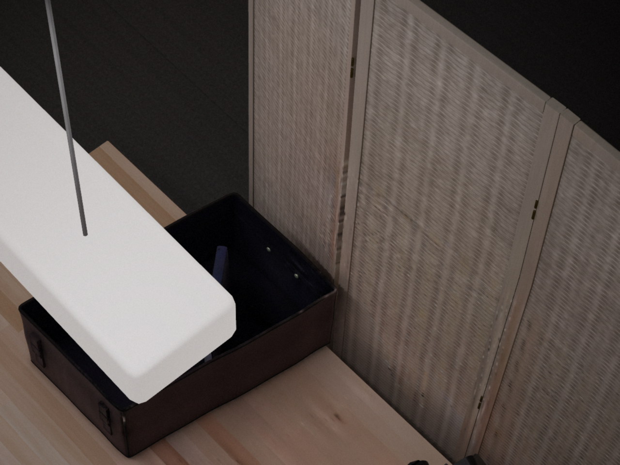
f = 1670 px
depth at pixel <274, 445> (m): 3.11
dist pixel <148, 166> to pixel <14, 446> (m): 1.43
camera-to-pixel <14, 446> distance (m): 3.09
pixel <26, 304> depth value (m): 3.04
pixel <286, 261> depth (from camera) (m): 3.17
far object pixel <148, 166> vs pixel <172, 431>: pixel <148, 166>
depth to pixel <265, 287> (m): 3.27
